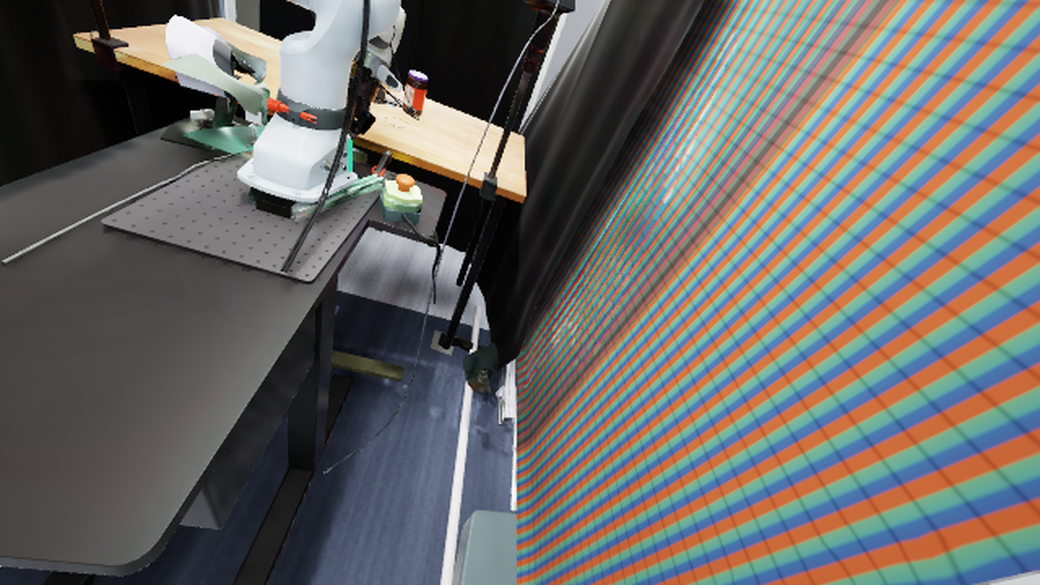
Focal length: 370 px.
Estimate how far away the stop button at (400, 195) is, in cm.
83.3
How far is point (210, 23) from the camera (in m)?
1.281
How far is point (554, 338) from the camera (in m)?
1.291
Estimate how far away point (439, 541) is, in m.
1.152
